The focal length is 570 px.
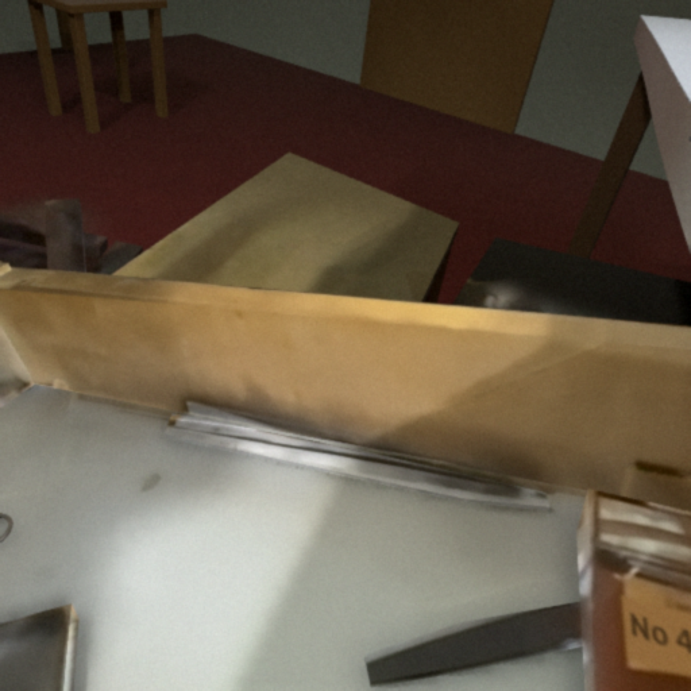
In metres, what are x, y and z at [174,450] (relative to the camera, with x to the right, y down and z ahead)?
(-0.074, 0.045, 0.244)

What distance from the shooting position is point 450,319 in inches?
7.55

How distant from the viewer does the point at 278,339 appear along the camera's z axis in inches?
8.48

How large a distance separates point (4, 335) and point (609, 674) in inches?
10.94

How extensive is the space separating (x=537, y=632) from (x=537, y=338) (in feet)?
0.282

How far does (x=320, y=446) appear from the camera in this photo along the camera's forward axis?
0.778 feet

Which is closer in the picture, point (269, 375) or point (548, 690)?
point (548, 690)

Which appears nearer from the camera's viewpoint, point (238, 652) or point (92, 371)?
point (238, 652)

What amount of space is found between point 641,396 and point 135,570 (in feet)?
0.579

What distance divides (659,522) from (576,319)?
6.7cm

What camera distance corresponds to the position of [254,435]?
24.6 cm

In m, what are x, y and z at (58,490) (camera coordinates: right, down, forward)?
(-0.115, 0.058, 0.227)

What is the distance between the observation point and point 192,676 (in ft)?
0.526

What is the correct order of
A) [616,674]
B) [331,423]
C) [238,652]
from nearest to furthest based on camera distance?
[616,674] → [238,652] → [331,423]

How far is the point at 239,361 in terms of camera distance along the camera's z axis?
0.231 m

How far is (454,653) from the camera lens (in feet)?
0.518

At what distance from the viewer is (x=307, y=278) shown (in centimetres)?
70.2
